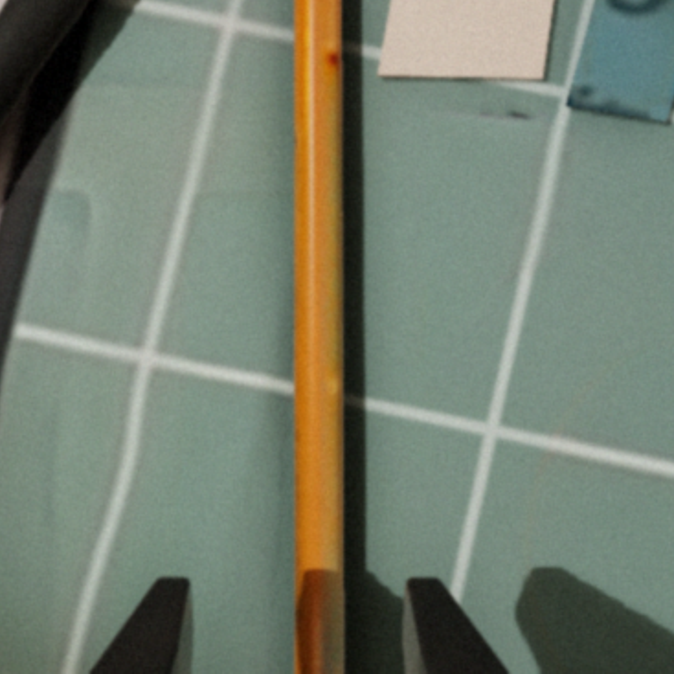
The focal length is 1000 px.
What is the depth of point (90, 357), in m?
0.16
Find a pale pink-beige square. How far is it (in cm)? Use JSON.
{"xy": [456, 30], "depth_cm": 16.3}
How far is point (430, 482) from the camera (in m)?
0.16
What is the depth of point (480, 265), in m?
0.16
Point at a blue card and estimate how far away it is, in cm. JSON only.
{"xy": [623, 39], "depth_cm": 16.3}
